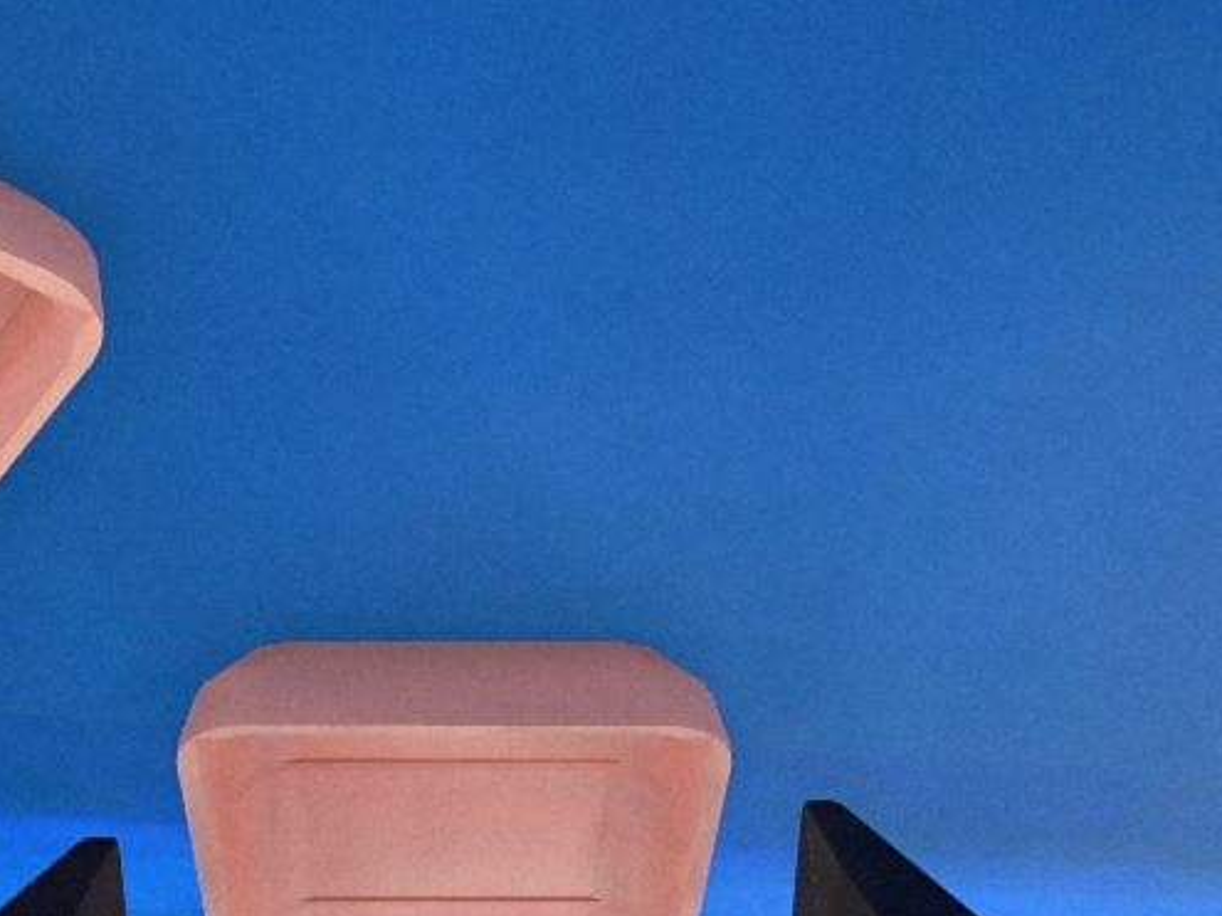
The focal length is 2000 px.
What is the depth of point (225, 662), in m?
0.161
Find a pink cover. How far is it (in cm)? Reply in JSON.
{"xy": [470, 867], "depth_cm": 18.4}
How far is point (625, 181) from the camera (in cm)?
12.1
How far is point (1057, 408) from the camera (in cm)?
13.7
